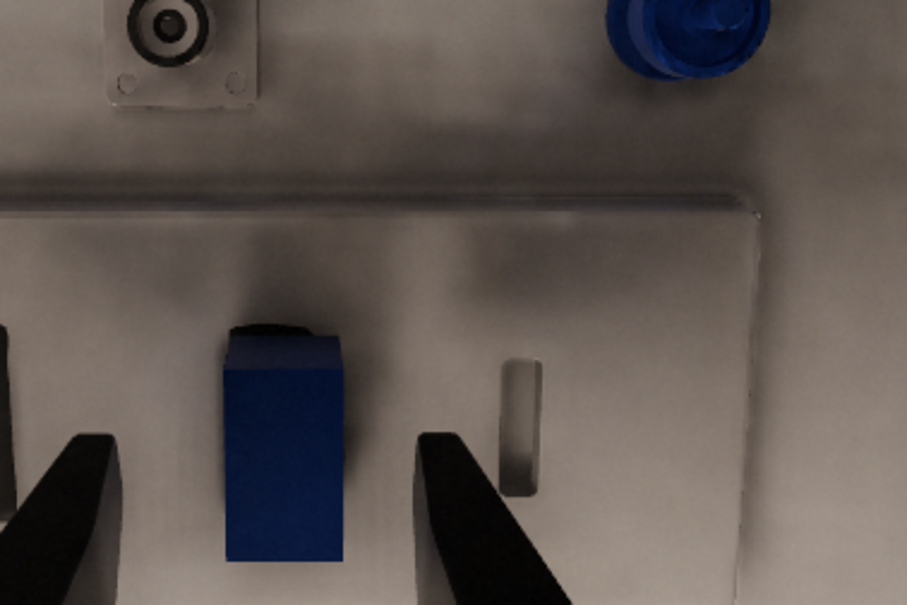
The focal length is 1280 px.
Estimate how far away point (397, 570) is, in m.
0.153
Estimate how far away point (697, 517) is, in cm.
15.1
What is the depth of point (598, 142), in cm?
15.1
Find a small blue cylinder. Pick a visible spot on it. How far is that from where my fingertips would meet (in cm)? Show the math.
Where the fingertips would meet: pixel (267, 465), depth ≈ 13.4 cm
Small blue cylinder: pixel (701, 8), depth ≈ 13.0 cm
Ahead = object depth - fingertip depth = 13.0 - 13.4 = -0.4 cm
Right of the fingertips ≈ 4.4 cm
Down from the fingertips ≈ -4.7 cm
Distance = √(ahead² + right² + down²) = √((-0.4)² + 4.4² + (-4.7)²) = 6.5 cm
